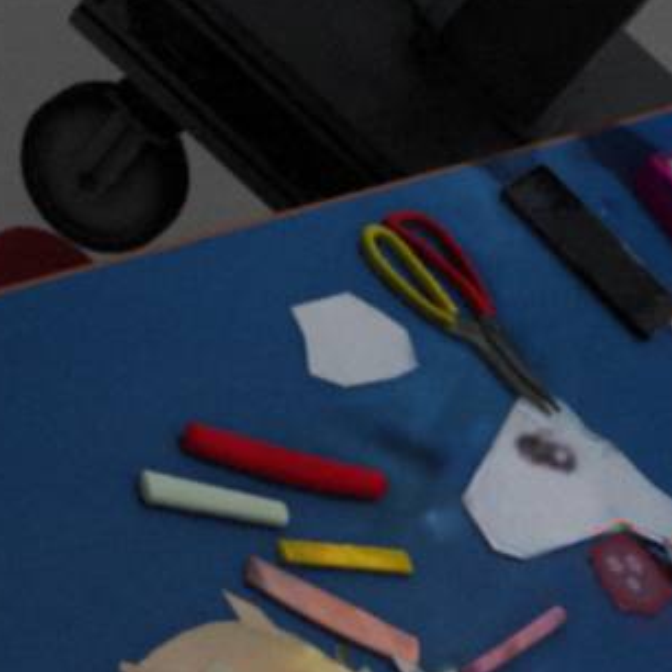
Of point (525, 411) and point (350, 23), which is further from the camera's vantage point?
point (350, 23)

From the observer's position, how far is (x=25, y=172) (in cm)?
329.0

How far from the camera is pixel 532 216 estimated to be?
2370mm

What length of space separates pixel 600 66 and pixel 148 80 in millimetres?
571

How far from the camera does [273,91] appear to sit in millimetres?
3021

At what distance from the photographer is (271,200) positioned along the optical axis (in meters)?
3.07

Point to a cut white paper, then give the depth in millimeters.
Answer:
[528,504], 2131 millimeters

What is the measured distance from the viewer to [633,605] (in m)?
2.13

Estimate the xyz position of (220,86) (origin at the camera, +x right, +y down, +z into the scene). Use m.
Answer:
(-0.120, -0.260, 3.152)

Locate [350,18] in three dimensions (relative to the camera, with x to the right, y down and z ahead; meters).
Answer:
(0.015, -0.329, 3.129)

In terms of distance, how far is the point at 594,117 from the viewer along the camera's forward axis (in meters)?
3.29

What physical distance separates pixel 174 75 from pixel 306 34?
0.14 metres

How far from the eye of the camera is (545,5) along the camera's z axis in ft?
10.16

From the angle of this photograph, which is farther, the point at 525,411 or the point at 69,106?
the point at 69,106

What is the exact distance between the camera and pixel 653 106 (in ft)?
11.10

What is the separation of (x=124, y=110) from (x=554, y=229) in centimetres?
90.7

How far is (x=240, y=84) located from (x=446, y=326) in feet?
3.33
